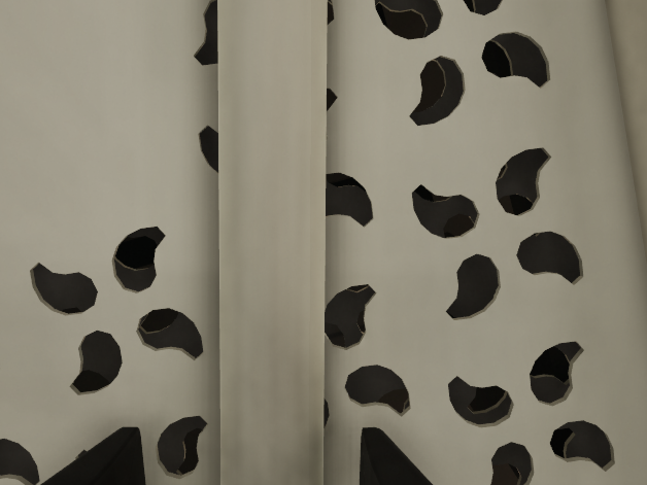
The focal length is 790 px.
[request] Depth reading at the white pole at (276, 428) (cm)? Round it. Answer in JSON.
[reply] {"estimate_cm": 12}
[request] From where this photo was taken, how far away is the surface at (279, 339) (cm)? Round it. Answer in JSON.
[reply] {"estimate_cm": 12}
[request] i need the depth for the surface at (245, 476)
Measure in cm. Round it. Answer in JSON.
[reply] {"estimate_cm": 12}
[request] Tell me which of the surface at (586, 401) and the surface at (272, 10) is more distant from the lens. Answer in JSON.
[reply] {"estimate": "surface at (586, 401)"}
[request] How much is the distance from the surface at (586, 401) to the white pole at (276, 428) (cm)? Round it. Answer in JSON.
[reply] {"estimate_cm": 5}
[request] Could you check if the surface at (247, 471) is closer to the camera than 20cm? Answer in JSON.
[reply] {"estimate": true}
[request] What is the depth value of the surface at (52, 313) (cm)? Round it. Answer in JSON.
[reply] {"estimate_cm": 13}
